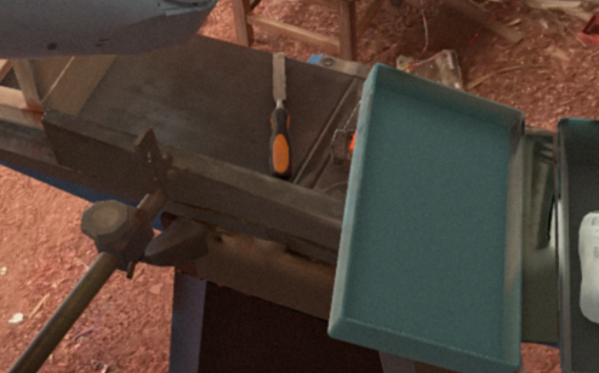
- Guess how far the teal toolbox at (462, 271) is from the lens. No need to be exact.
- 133 cm
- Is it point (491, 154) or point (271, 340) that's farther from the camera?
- point (271, 340)
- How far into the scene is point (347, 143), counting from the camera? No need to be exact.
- 158 cm
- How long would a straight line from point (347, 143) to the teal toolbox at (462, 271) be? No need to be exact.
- 33 cm
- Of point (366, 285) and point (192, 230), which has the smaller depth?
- point (366, 285)
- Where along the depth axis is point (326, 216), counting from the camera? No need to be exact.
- 141 cm
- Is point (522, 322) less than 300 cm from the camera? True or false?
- true
